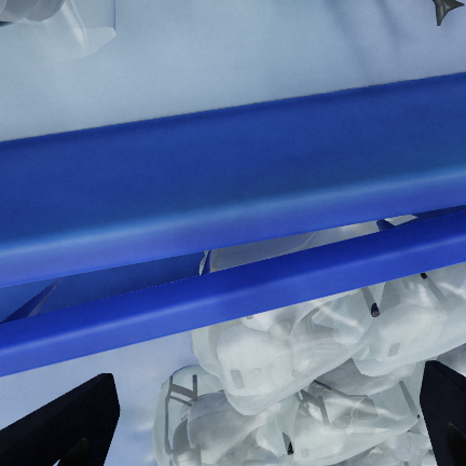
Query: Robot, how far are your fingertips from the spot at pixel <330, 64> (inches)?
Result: 5.9 inches.
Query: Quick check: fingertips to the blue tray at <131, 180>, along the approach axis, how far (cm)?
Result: 6.1 centimetres.
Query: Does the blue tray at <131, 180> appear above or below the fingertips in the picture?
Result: Above.
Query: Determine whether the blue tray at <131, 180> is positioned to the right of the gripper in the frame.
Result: No.
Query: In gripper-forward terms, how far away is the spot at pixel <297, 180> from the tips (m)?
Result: 0.052 metres.
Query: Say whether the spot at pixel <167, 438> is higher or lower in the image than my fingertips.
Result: Lower.
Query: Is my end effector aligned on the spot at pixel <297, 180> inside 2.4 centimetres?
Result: No.
